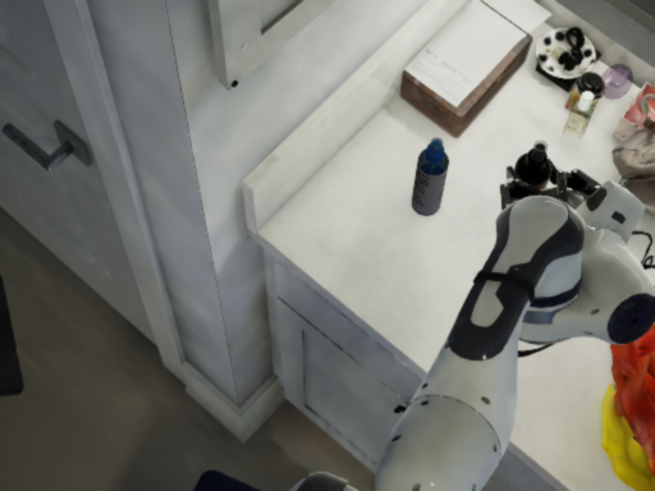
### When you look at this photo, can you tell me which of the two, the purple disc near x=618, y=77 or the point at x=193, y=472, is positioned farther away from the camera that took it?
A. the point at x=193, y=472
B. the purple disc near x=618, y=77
A.

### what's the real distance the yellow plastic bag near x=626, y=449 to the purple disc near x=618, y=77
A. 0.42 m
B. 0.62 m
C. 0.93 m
B.

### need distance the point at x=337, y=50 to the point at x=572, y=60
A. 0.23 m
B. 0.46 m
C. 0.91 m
B.

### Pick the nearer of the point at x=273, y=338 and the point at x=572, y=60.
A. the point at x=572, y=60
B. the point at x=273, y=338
A.

